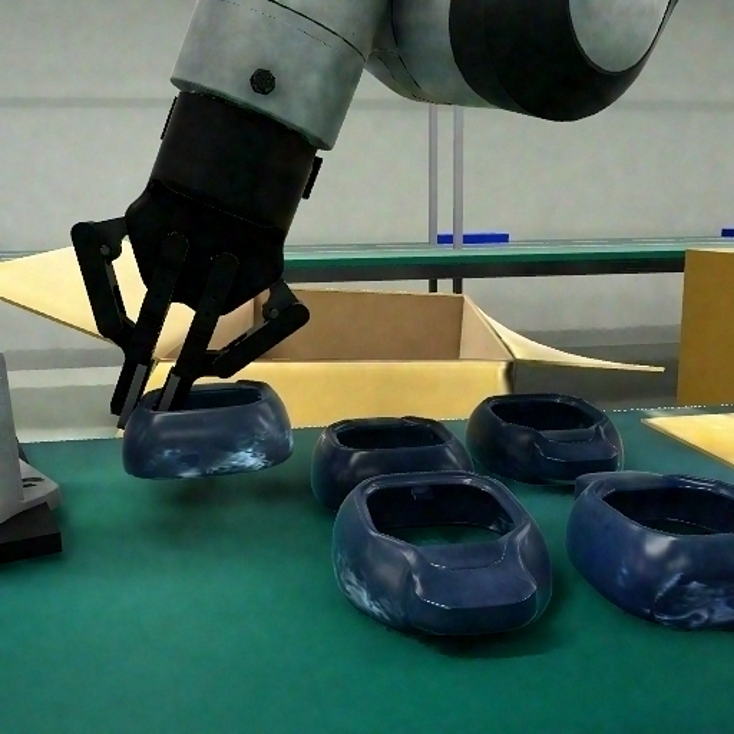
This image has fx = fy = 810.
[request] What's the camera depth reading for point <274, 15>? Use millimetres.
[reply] 363
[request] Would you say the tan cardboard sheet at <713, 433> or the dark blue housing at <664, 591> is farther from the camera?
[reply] tan cardboard sheet
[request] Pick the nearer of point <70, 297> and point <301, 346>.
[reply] point <70, 297>
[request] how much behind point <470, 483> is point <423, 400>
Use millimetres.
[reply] 308
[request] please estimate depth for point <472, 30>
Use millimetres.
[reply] 359
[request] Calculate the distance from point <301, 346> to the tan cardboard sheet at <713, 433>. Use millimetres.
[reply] 719
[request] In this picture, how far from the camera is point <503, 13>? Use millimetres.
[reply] 343
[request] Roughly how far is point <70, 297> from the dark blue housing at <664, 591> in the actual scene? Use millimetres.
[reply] 659
